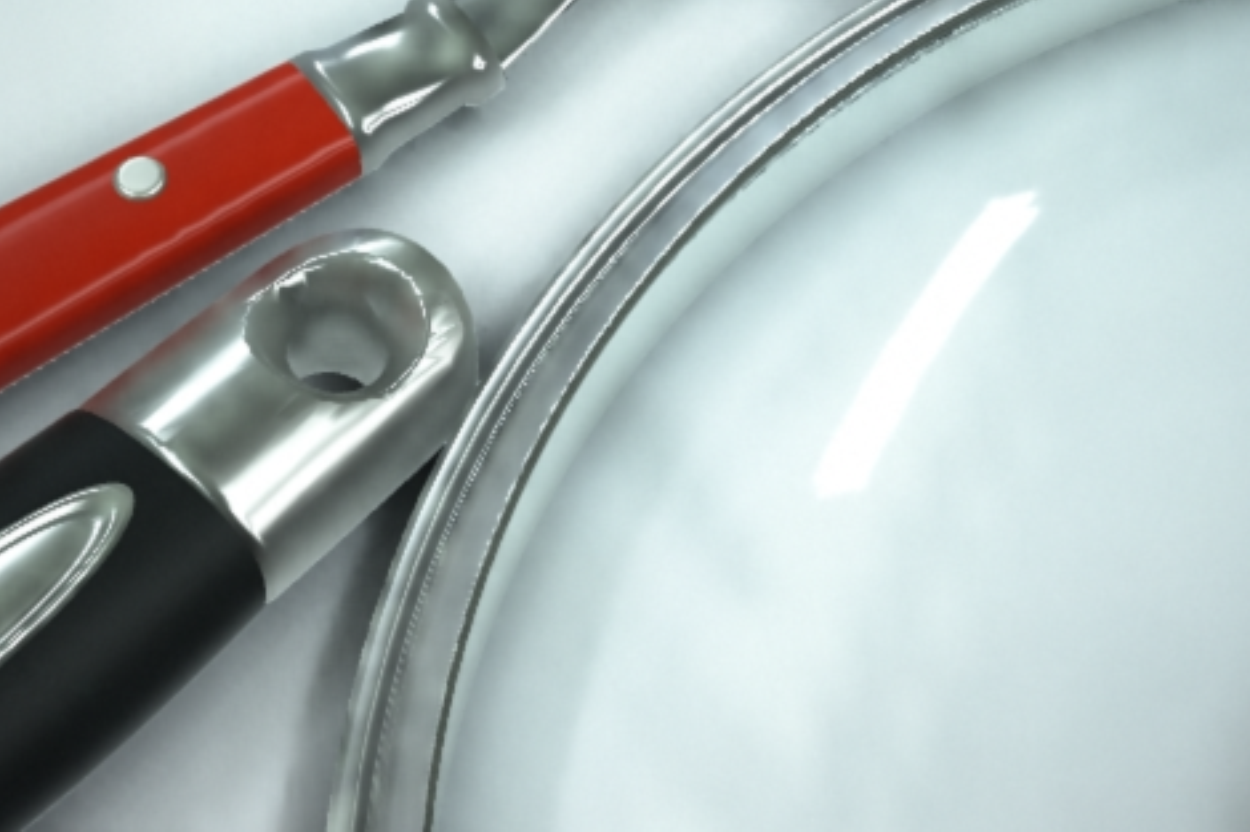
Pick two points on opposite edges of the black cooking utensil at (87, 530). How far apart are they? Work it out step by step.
Real size ≈ 2.6 cm
Edge pixels: (17, 446), (203, 669)
Size in pixels = √((203 − 17)² + (669 − 446)²) = 290 px
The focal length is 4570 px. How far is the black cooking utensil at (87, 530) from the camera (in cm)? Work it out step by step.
Depth = focal length × real size / size in pixels = 4570 × 2.6 / 290 = 41.0 cm
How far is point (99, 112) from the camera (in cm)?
44.9
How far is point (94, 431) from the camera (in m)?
0.408
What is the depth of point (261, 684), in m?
0.416
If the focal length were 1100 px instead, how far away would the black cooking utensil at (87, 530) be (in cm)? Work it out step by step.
Depth = focal length × real size / size in pixels = 1100 × 2.6 / 290 = 9.9 cm
